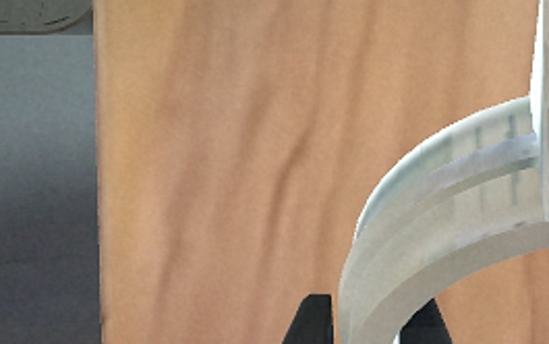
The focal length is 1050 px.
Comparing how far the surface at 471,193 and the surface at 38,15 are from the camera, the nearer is the surface at 471,193.
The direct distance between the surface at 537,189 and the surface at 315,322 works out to 32 millimetres.
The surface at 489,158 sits 107 millimetres from the camera.
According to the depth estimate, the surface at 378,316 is 114 millimetres from the camera.
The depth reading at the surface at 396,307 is 112 millimetres.
